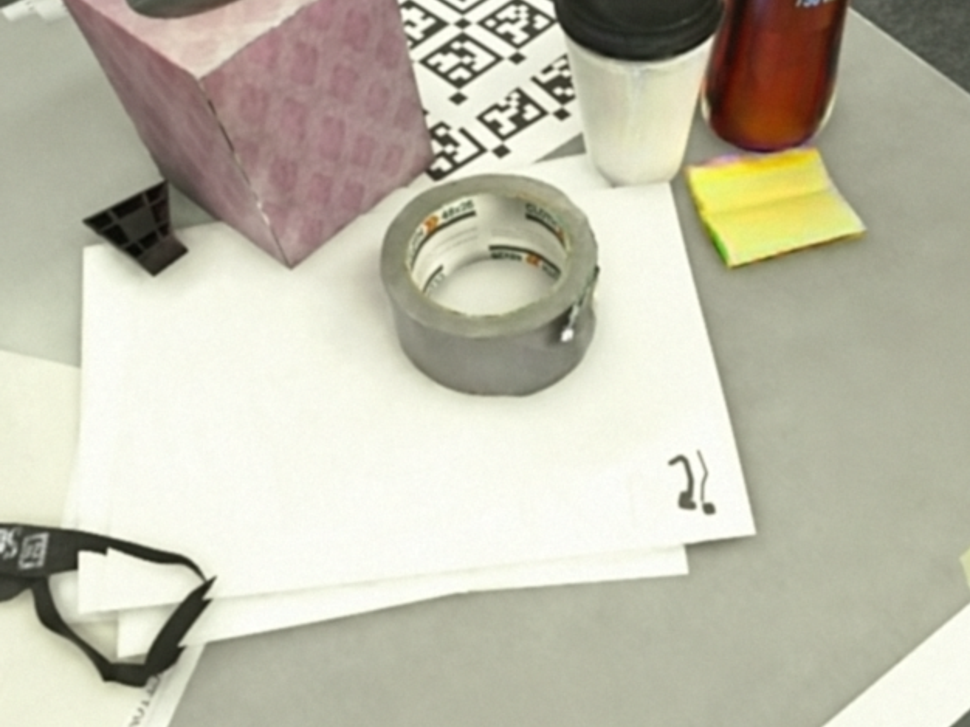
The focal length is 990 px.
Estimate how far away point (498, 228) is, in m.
0.503
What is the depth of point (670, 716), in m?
0.411
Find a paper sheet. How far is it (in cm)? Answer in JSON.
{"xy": [248, 620], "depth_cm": 43.0}
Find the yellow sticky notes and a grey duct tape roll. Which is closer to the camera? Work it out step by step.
Yellow sticky notes: pixel (741, 217), depth ≈ 53.8 cm
Grey duct tape roll: pixel (569, 315), depth ≈ 44.5 cm
Depths: 44.5 < 53.8
Answer: grey duct tape roll
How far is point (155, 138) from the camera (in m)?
0.522
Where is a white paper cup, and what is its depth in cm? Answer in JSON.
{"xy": [625, 144], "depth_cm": 51.9}
